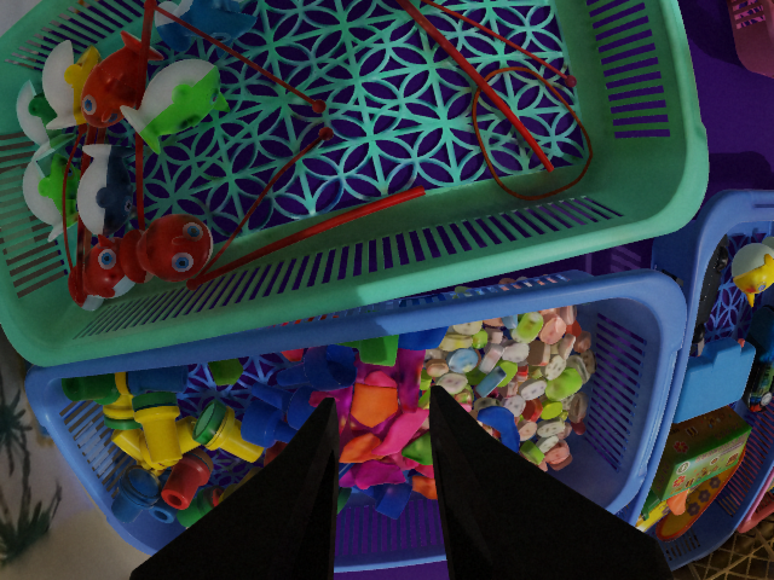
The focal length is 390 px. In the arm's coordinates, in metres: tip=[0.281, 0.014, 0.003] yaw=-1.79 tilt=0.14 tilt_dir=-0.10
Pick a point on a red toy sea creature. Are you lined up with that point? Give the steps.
Red toy sea creature: at (166, 249)
Spot straight below the gripper: (382, 361)
Gap right in the picture ≈ -0.073 m
Gap up in the picture ≈ 0.043 m
Picture right, in the arm's axes = (cos(yaw), sin(yaw)) = (cos(-1.79), sin(-1.79)) = (-0.217, -0.976)
Picture up, in the arm's axes = (-sin(yaw), cos(yaw)) = (0.976, -0.217)
Move = gap right × picture right + gap up × picture up = -0.073 × (-0.217, -0.976) + 0.043 × (0.976, -0.217) = (0.058, 0.062) m
New position = tip + move = (0.281, 0.014) + (0.058, 0.062) = (0.339, 0.076) m
Distance to move = √(0.058² + 0.062²) = 0.085 m
Lined up (within 0.02 m)? 0.085 ≥ 0.02, so no
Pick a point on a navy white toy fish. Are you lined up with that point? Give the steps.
Navy white toy fish: at (97, 181)
Spot straight below the gripper: (382, 361)
Gap right in the picture ≈ -0.105 m
Gap up in the picture ≈ 0.071 m
Picture right, in the arm's axes = (cos(yaw), sin(yaw)) = (cos(-1.79), sin(-1.79)) = (-0.217, -0.976)
Picture up, in the arm's axes = (-sin(yaw), cos(yaw)) = (0.976, -0.217)
Move = gap right × picture right + gap up × picture up = -0.105 × (-0.217, -0.976) + 0.071 × (0.976, -0.217) = (0.092, 0.087) m
New position = tip + move = (0.281, 0.014) + (0.092, 0.087) = (0.373, 0.101) m
Distance to move = √(0.092² + 0.087²) = 0.127 m
Lined up (within 0.02 m)? 0.127 ≥ 0.02, so no
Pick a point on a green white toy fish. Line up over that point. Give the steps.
Green white toy fish: at (184, 93)
Spot straight below the gripper: (382, 361)
Gap right in the picture ≈ -0.061 m
Gap up in the picture ≈ 0.095 m
Picture right, in the arm's axes = (cos(yaw), sin(yaw)) = (cos(-1.79), sin(-1.79)) = (-0.217, -0.976)
Picture up, in the arm's axes = (-sin(yaw), cos(yaw)) = (0.976, -0.217)
Move = gap right × picture right + gap up × picture up = -0.061 × (-0.217, -0.976) + 0.095 × (0.976, -0.217) = (0.106, 0.039) m
New position = tip + move = (0.281, 0.014) + (0.106, 0.039) = (0.387, 0.053) m
Distance to move = √(0.106² + 0.039²) = 0.113 m
Already lined up (within 0.02 m)? 0.113 ≥ 0.02, so no
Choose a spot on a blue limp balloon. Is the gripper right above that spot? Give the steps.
Blue limp balloon: at (485, 416)
Spot straight below the gripper: (382, 361)
Gap right in the picture ≈ 0.043 m
Gap up in the picture ≈ -0.036 m
Picture right, in the arm's axes = (cos(yaw), sin(yaw)) = (cos(-1.79), sin(-1.79)) = (-0.217, -0.976)
Picture up, in the arm's axes = (-sin(yaw), cos(yaw)) = (0.976, -0.217)
Move = gap right × picture right + gap up × picture up = 0.043 × (-0.217, -0.976) + (-0.036) × (0.976, -0.217) = (-0.044, -0.034) m
New position = tip + move = (0.281, 0.014) + (-0.044, -0.034) = (0.237, -0.020) m
Distance to move = √((-0.044)² + (-0.034)²) = 0.056 m
Lined up (within 0.02 m)? 0.056 ≥ 0.02, so no
